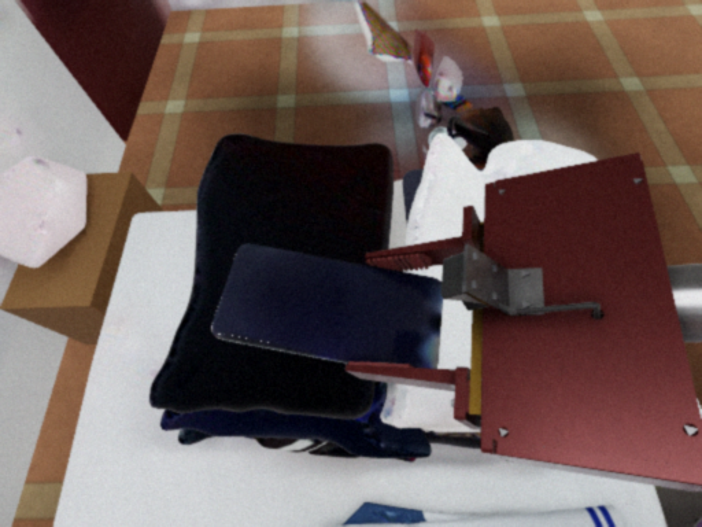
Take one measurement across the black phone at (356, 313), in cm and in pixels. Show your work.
True size ≈ 15.7 cm
Opposite edges: (223, 289), (441, 329)
Apparent size = √((441 − 223)² + (329 − 289)²) = 222 px
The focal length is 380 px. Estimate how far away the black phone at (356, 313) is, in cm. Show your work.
Distance = focal length × true size ÷ apparent size = 380 × 15.7 ÷ 222 = 26.9 cm
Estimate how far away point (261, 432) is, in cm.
43.5
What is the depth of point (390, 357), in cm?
25.9
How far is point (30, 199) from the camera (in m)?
1.016
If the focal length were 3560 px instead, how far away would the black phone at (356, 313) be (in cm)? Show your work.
Distance = focal length × true size ÷ apparent size = 3560 × 15.7 ÷ 222 = 251.8 cm
